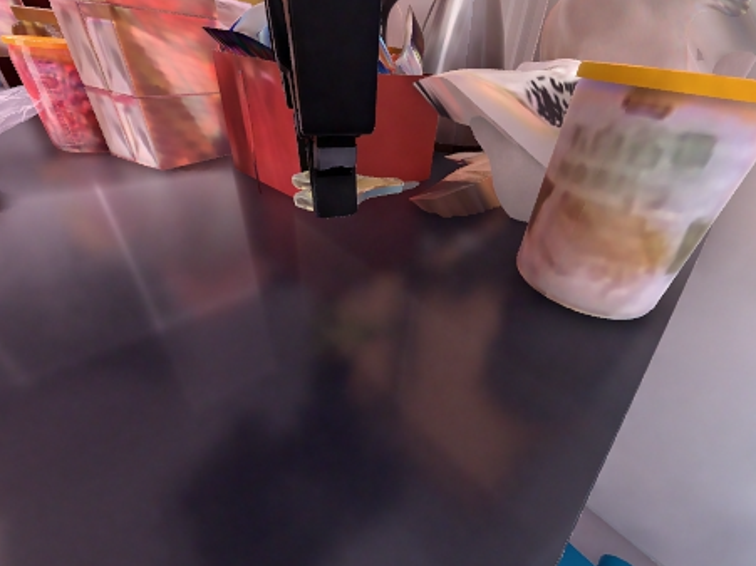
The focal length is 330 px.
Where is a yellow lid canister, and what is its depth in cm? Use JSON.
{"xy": [634, 203], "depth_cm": 17.0}
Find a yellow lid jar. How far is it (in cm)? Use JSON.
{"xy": [39, 76], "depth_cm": 30.7}
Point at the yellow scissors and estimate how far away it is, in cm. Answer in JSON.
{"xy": [362, 191], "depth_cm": 18.5}
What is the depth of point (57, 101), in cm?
32.0
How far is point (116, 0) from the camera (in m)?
0.263
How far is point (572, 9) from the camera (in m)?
0.336
